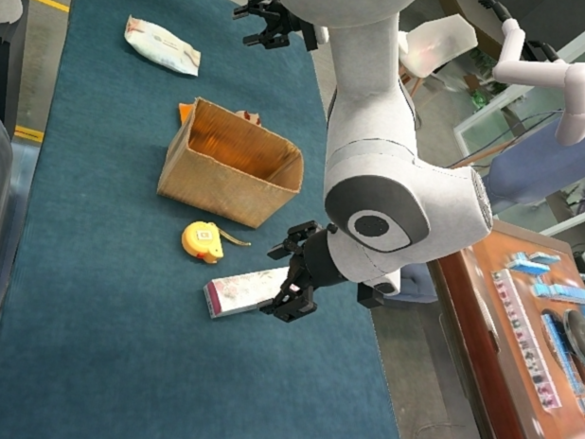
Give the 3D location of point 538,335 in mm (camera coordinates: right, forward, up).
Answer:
(833, 1350, -393)

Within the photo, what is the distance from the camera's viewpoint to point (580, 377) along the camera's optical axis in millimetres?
1375

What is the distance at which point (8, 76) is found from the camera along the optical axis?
801 millimetres

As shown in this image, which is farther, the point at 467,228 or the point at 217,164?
the point at 217,164

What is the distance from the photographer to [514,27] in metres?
1.574

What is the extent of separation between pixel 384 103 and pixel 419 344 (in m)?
1.970

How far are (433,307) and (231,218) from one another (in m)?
1.862

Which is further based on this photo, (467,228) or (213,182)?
(213,182)

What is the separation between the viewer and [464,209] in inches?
14.86

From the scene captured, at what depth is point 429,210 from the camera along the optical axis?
1.236ft

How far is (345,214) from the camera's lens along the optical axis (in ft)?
1.217

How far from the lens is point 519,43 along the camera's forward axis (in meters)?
1.508

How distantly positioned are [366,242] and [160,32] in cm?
79.4

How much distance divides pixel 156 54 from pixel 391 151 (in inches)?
28.98

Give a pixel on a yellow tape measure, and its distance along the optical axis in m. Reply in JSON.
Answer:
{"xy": [204, 243], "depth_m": 0.727}

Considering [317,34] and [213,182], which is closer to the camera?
[213,182]

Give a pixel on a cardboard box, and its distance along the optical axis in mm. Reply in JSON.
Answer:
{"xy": [208, 146], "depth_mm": 825}

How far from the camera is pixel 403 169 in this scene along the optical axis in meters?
0.360

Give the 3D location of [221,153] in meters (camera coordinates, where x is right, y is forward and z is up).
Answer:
(-0.153, 0.843, 0.141)
